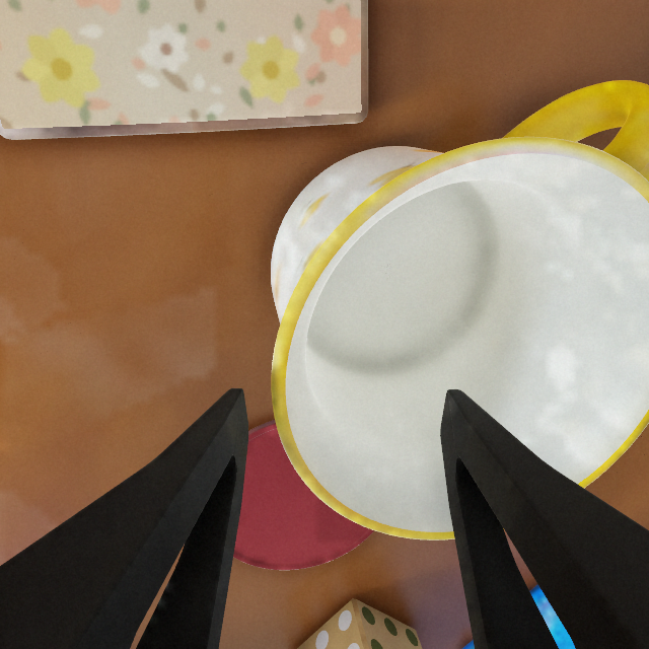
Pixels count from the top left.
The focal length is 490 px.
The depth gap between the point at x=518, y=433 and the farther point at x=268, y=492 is 0.07 metres.
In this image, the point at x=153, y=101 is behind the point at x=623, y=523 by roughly 0.08 metres.
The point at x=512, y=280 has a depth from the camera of 0.18 metres.
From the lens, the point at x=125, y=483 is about 0.07 metres away.
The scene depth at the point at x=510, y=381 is 0.16 metres.
